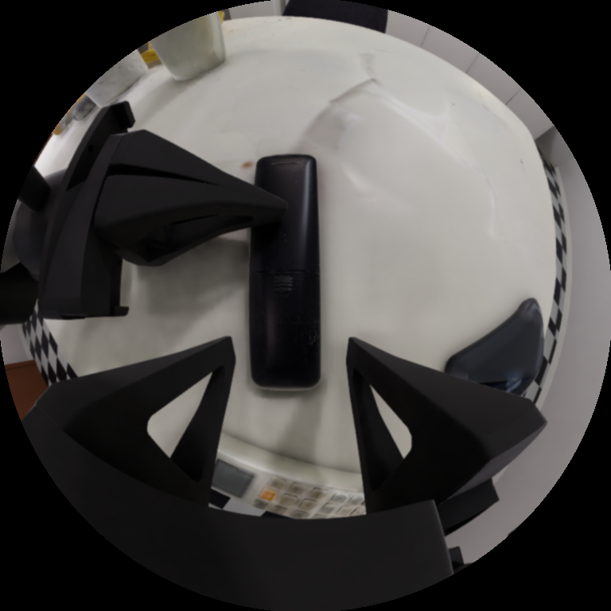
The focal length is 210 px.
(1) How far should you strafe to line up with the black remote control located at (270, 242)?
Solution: The TCP must translate sideways to align with the black remote control located at (270, 242), by 1.0 cm left.
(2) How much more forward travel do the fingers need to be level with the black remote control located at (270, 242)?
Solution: The forward offset of the black remote control located at (270, 242) from the gripper's fingertips along the tool axis is 2.8 cm.
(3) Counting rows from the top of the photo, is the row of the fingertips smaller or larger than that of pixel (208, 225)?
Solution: The row number is larger for the fingertips.
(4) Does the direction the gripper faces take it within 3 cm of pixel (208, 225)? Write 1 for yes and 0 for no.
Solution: 0
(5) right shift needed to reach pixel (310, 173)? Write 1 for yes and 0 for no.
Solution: 1
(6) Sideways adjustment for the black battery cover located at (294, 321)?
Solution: Lining my fingers up with the black battery cover located at (294, 321) takes a sideways move of 0.2 cm right.
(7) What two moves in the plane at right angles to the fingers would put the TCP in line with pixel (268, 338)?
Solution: You point straight at pixel (268, 338) after moving 1.0 cm left and 0.2 cm up.
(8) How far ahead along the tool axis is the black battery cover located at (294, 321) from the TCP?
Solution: The approach depth from the fingertips to the black battery cover located at (294, 321) is about 0.9 cm.
